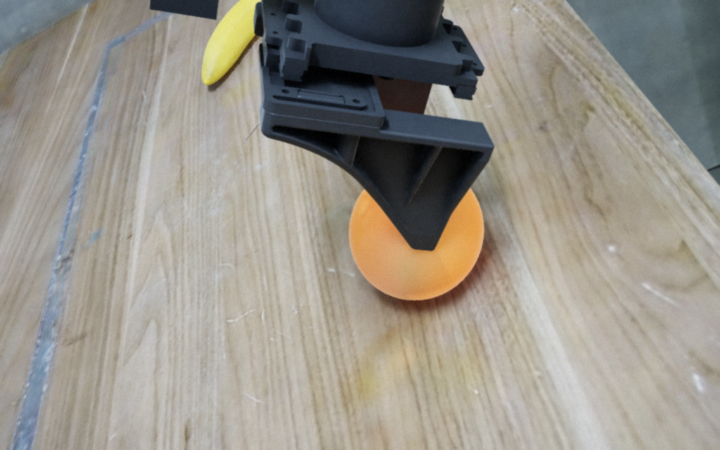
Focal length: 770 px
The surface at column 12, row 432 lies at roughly 53.9 centimeters from the camera.
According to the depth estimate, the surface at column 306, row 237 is 53.6 centimeters from the camera.
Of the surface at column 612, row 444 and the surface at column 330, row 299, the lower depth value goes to the surface at column 612, row 444.
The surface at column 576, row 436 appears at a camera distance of 34.6 centimeters.
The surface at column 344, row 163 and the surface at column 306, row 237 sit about 20.8 centimeters from each other.
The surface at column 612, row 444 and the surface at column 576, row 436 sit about 1.6 centimeters from each other.
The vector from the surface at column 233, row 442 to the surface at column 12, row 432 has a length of 20.1 centimeters.
